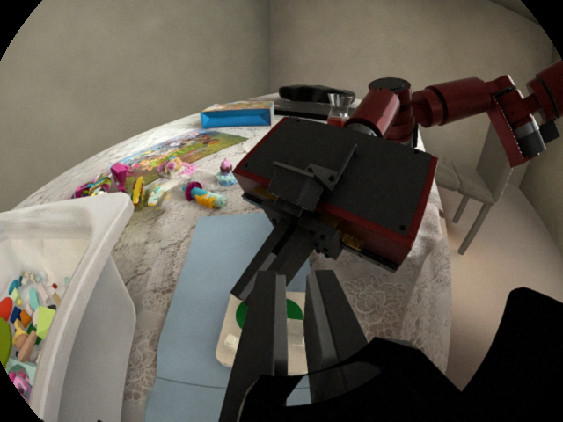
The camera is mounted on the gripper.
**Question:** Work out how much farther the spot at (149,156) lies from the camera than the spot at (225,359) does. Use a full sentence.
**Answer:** The range offset of the spot at (149,156) beyond the spot at (225,359) is 12.8in.

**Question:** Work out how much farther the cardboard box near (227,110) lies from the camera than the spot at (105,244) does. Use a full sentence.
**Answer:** The range offset of the cardboard box near (227,110) beyond the spot at (105,244) is 19.3in.

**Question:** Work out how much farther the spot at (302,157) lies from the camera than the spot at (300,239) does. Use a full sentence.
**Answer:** The range offset of the spot at (302,157) beyond the spot at (300,239) is 1.1in.

